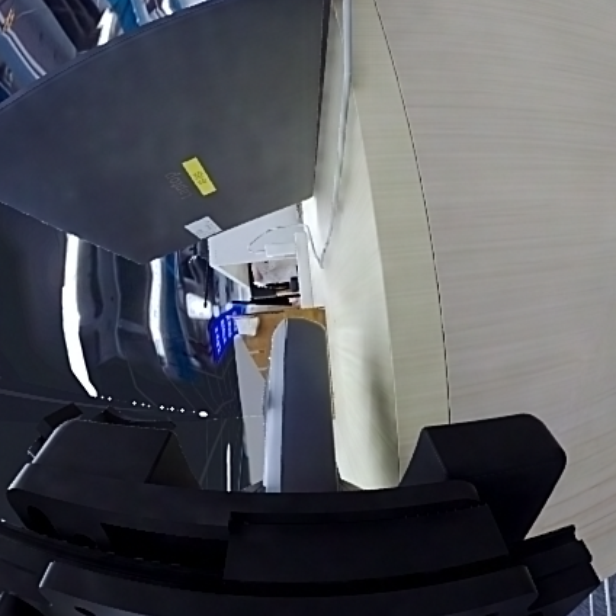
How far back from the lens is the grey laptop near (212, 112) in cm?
23.1 cm
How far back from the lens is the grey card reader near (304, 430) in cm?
14.6 cm
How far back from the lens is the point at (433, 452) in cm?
4.7 cm
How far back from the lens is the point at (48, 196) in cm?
23.4 cm
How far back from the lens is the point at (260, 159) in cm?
32.8 cm
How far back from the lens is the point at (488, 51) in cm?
17.2 cm
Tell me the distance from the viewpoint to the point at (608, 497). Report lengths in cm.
16.3 cm
